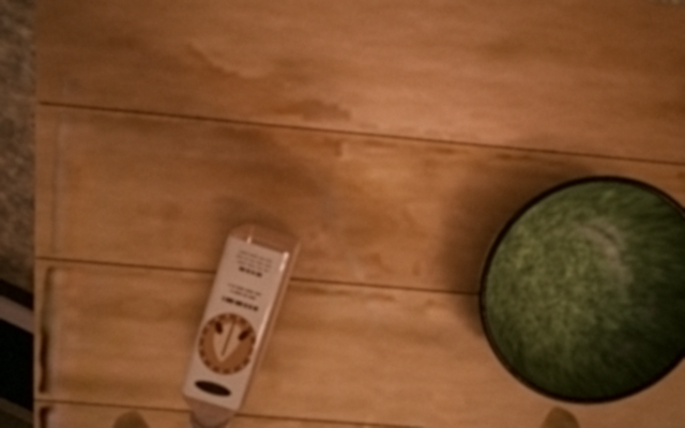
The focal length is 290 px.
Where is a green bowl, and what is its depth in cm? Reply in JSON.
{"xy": [602, 322], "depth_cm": 28.6}
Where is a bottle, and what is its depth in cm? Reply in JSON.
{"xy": [271, 258], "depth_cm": 23.1}
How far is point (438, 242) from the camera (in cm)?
28.9
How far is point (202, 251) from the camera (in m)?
0.287
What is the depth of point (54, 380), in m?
0.295
